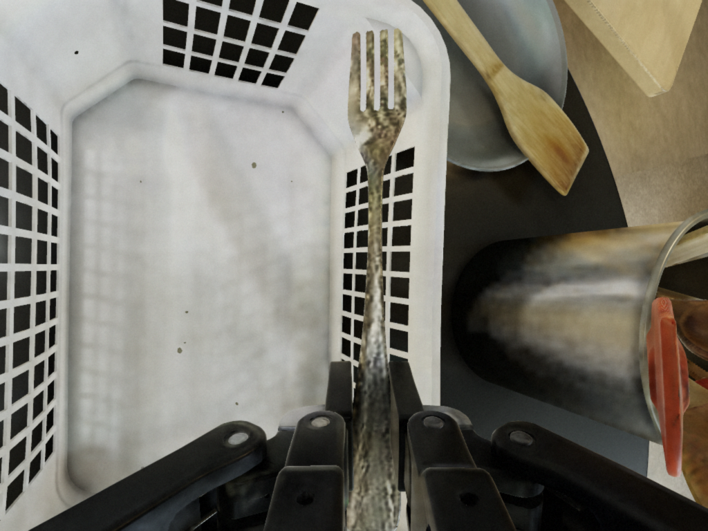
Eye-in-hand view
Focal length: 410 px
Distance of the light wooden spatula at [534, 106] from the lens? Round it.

It's 35 cm away.

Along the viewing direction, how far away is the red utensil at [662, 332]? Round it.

Depth: 11 cm.

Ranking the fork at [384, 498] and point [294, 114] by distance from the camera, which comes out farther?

Point [294, 114] is deeper.

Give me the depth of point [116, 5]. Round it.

Its depth is about 19 cm.

